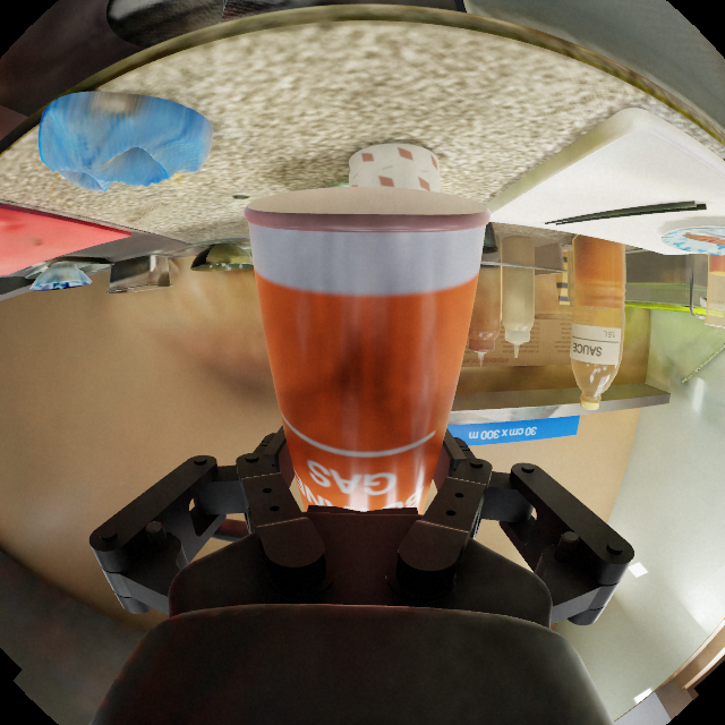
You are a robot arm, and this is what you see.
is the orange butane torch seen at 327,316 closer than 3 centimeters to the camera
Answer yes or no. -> No
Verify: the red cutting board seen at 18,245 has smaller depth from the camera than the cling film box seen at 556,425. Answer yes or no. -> Yes
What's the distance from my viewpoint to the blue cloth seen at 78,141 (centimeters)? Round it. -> Approx. 10 centimeters
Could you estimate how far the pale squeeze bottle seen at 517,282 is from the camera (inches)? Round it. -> Approx. 21 inches
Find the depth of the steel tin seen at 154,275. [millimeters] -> Approx. 609 millimeters
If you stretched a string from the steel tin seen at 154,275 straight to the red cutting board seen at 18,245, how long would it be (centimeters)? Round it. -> Approx. 36 centimeters
